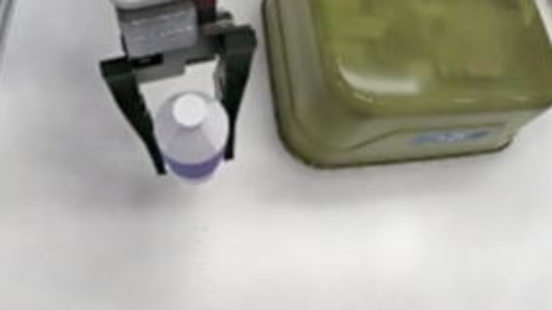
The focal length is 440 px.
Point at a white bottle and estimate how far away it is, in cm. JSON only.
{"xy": [197, 139], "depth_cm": 27.5}
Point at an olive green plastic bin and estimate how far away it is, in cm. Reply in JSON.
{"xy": [478, 45], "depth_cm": 45.2}
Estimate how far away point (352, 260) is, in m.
0.520
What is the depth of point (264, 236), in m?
0.515
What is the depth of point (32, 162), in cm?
50.2
